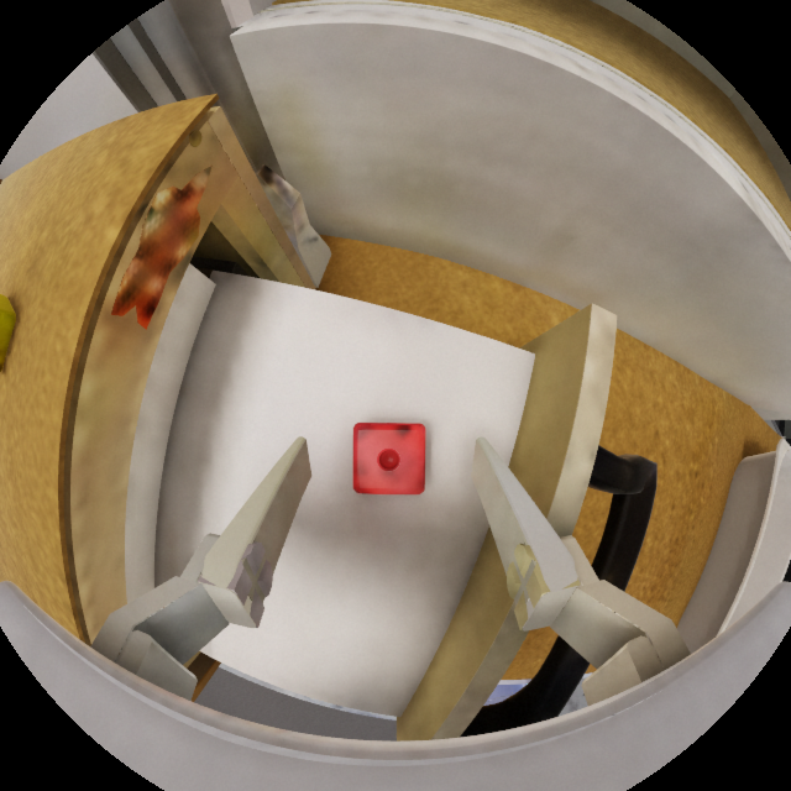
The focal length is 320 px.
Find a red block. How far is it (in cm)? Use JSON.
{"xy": [380, 466], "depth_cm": 14.6}
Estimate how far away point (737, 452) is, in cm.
30.3
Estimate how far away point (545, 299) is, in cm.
31.6
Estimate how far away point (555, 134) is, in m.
0.112
